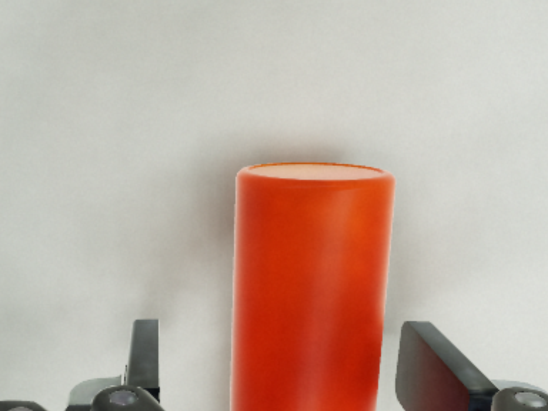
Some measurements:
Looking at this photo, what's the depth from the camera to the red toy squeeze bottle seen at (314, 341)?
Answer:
About 14.8 cm.
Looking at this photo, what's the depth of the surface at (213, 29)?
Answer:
About 16.6 cm.
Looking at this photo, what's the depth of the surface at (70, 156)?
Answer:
About 16.7 cm.
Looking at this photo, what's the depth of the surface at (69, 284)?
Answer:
About 17.5 cm.
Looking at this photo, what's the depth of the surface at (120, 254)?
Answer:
About 17.5 cm.
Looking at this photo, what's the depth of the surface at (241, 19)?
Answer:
About 16.6 cm.
